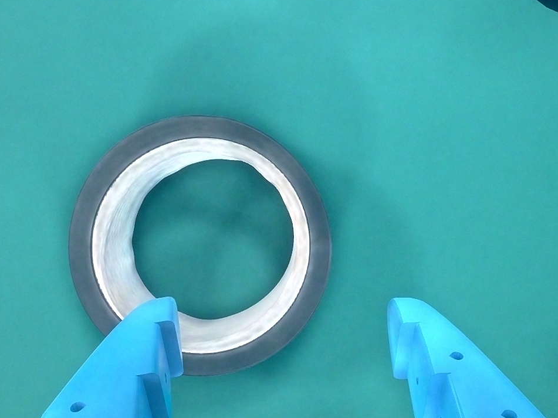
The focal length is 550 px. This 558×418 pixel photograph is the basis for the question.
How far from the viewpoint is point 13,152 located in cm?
12.8

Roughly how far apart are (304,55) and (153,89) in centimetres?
3.5

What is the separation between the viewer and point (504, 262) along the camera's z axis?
127 mm

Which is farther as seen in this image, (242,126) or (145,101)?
(145,101)

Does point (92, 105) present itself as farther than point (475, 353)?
Yes

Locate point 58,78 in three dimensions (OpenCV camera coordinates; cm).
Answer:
(-5.1, -3.0, 12.7)

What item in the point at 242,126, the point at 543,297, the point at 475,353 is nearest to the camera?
the point at 475,353

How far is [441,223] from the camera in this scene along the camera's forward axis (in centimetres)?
12.7

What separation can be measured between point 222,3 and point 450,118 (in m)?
0.06

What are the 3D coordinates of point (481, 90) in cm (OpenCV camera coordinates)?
(4.6, -2.7, 12.5)

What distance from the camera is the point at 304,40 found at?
0.13m

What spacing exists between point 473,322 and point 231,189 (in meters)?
0.06

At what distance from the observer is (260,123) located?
0.13 m

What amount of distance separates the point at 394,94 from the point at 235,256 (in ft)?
0.17

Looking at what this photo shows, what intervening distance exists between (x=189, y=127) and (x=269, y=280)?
0.04 meters

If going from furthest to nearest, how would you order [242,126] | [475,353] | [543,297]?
[543,297], [242,126], [475,353]

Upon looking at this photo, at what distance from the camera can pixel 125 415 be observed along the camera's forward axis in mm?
62

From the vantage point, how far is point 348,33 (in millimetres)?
125

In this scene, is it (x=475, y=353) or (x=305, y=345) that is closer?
(x=475, y=353)

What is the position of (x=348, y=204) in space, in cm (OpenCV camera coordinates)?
(1.6, -0.1, 12.7)

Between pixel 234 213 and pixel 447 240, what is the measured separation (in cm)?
5.0

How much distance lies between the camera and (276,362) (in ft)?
0.42

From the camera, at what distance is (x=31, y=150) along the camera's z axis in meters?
0.13
